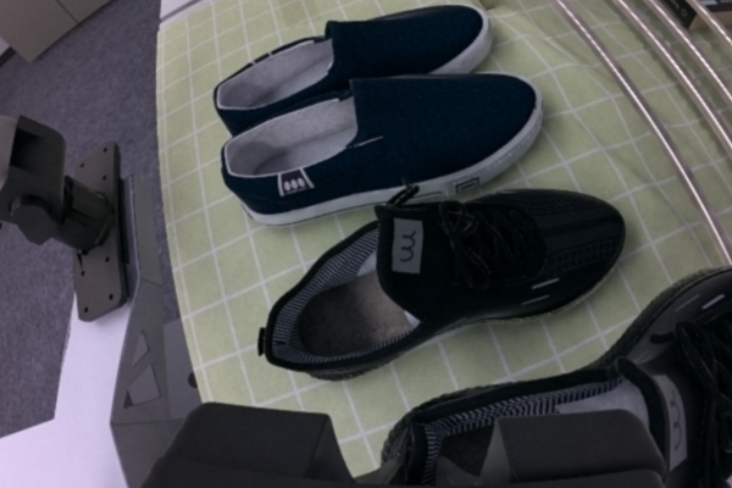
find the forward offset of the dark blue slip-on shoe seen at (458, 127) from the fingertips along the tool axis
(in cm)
20.8 cm forward.
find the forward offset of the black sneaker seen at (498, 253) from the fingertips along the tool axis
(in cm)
12.5 cm forward.
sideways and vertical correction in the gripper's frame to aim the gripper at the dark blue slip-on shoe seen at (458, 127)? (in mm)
Move the gripper 24 mm to the right and 101 mm up.
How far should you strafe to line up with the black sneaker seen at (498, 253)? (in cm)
Around 4.4 cm to the right.
